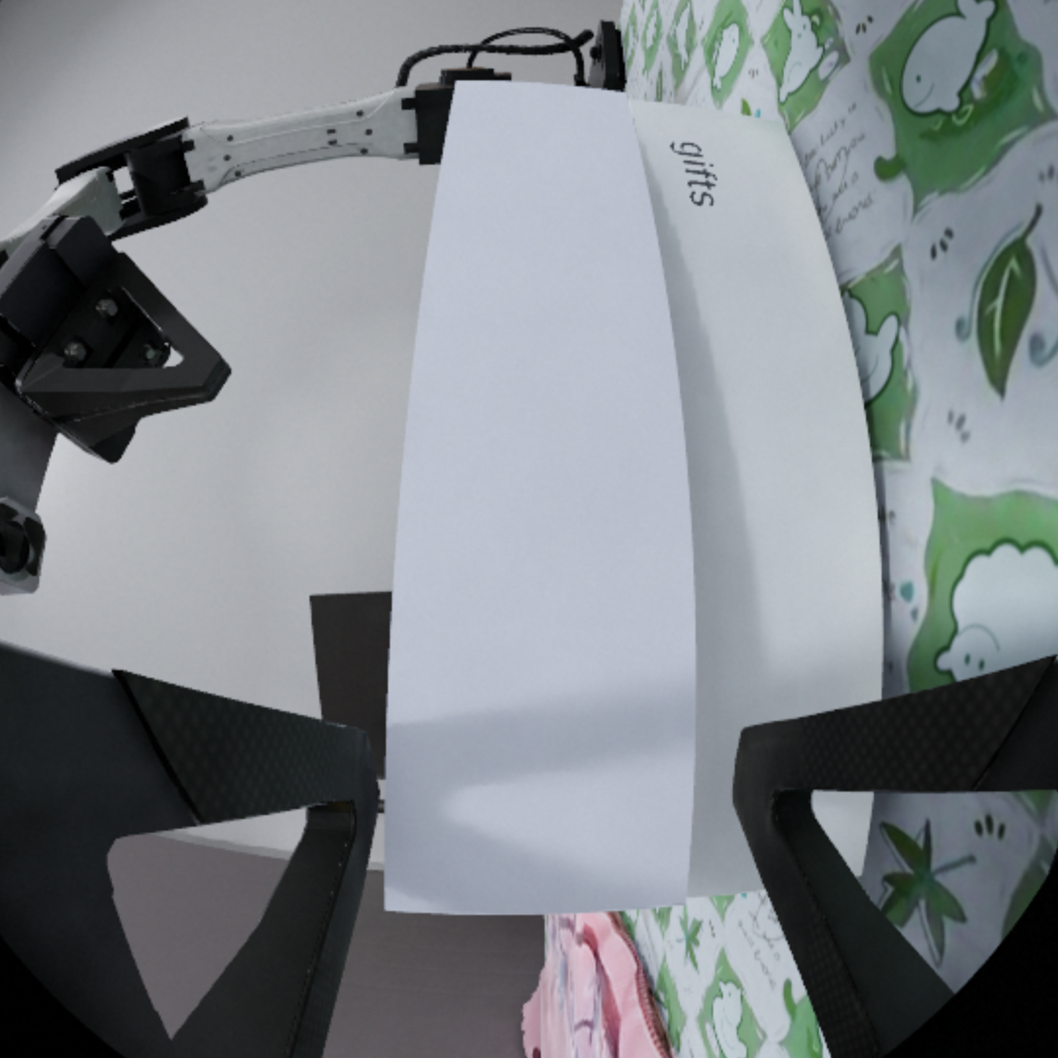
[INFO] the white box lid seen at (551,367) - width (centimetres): 5
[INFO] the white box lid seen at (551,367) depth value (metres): 0.09
